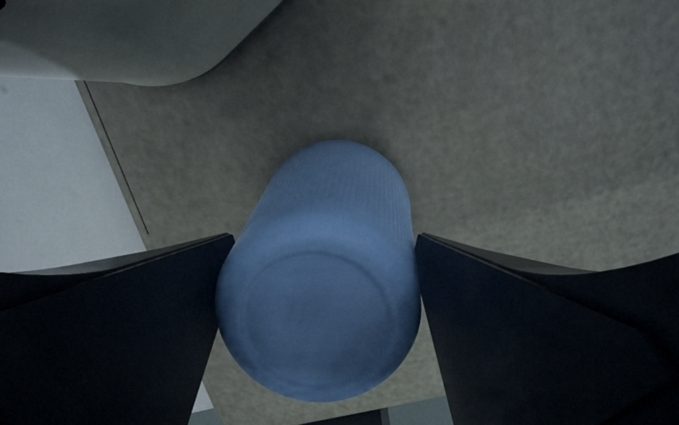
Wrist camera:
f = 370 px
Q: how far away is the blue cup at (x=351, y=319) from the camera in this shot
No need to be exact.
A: About 10 centimetres
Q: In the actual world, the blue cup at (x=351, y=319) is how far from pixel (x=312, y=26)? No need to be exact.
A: About 14 centimetres
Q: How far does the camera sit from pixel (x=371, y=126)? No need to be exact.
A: About 19 centimetres
